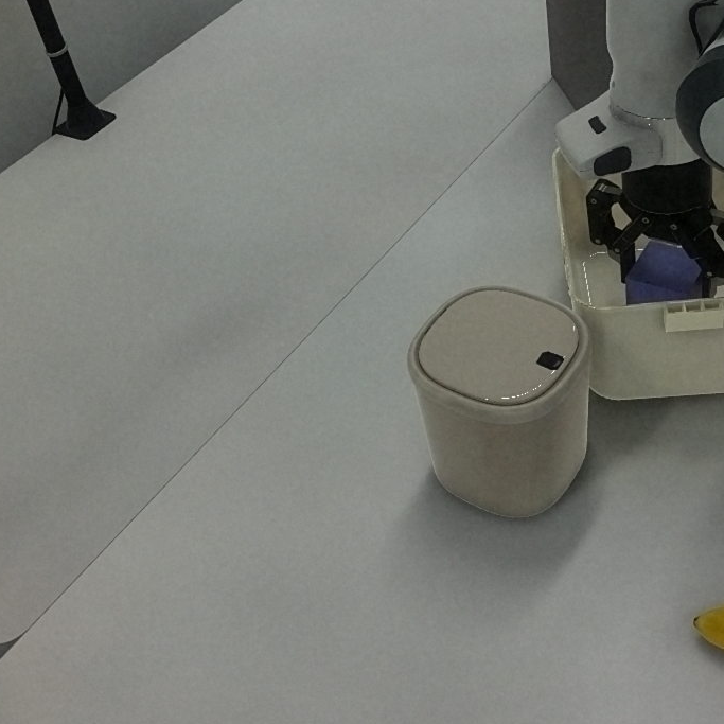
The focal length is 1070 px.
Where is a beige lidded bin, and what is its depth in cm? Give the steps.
Location: (480, 420)
Opposite edges: (490, 512), (503, 286)
Apparent size = sqrt((503 - 490)^2 + (512 - 286)^2) = 226 px
Real size ≈ 18.5 cm
Distance from the camera = focal length * real size / apparent size = 1070 * 18.5 / 226 = 87.6 cm
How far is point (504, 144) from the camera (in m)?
1.29
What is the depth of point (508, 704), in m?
0.76
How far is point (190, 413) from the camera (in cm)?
103.6
